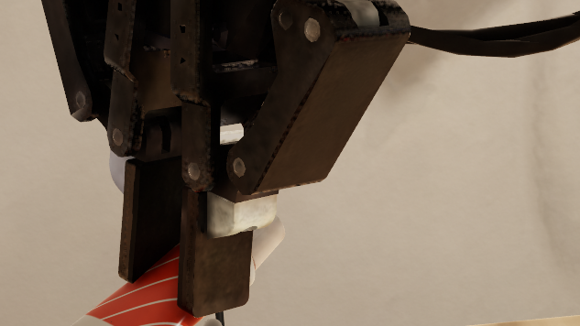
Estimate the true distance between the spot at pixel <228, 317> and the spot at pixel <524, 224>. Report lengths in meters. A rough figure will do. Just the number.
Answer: 0.3
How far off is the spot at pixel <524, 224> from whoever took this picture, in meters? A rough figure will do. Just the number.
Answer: 1.4
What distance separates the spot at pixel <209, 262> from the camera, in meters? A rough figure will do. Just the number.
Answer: 0.4
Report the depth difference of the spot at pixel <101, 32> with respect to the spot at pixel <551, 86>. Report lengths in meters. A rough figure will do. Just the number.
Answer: -0.9
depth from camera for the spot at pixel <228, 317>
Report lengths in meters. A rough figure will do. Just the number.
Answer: 1.4
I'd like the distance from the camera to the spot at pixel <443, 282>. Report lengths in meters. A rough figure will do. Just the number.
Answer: 1.4
